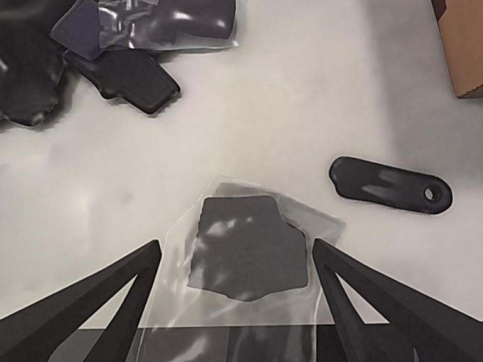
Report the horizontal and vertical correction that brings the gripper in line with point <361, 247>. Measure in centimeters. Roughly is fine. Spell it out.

ten centimetres right; two centimetres down

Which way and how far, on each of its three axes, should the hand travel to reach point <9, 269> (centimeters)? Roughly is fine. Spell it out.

eighteen centimetres left; three centimetres down; one centimetre forward

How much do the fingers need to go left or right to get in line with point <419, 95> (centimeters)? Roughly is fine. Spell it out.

seventeen centimetres right

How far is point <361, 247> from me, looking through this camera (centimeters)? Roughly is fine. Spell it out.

thirteen centimetres

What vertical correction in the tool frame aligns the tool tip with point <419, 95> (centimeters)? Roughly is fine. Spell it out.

nine centimetres up

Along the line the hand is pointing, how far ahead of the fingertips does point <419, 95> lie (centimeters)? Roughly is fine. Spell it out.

nine centimetres

